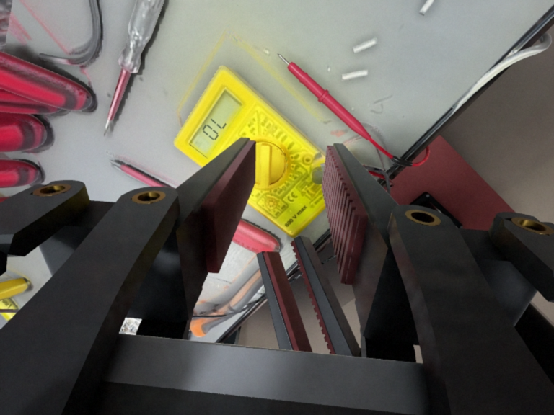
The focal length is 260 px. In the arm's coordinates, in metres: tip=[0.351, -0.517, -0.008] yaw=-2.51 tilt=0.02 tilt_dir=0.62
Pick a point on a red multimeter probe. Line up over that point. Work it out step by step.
Red multimeter probe: pixel (342, 114)
Where the gripper would land: (294, 135)
Error right in the image ≈ 0.034 m
Error up in the image ≈ 0.015 m
Image right, in the arm's axes = (cos(yaw), sin(yaw)) = (cos(-2.51), sin(-2.51)) = (-0.807, -0.590)
Image up, in the arm's axes = (-sin(yaw), cos(yaw)) = (0.590, -0.807)
Move = error right · image right + error up · image up = 0.034 · (-0.807, -0.590) + 0.015 · (0.590, -0.807) = (-0.019, -0.032) m
Goal = tip + move = (0.351, -0.517) + (-0.019, -0.032) = (0.332, -0.549) m
Length of the move = √((-0.019)² + (-0.032)²) = 0.037 m
Lined up to begin with (within 0.02 m)? 0.037 ≥ 0.02, so no
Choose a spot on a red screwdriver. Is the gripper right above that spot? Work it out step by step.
Red screwdriver: pixel (14, 173)
Where the gripper would land: (294, 135)
Error right in the image ≈ -0.234 m
Error up in the image ≈ -0.048 m
Image right, in the arm's axes = (cos(yaw), sin(yaw)) = (cos(-2.51), sin(-2.51)) = (-0.807, -0.590)
Image up, in the arm's axes = (-sin(yaw), cos(yaw)) = (0.590, -0.807)
Move = error right · image right + error up · image up = -0.234 · (-0.807, -0.590) + (-0.048) · (0.590, -0.807) = (0.161, 0.177) m
Goal = tip + move = (0.351, -0.517) + (0.161, 0.177) = (0.512, -0.340) m
Length of the move = √(0.161² + 0.177²) = 0.239 m
Lined up (within 0.02 m)? 0.239 ≥ 0.02, so no
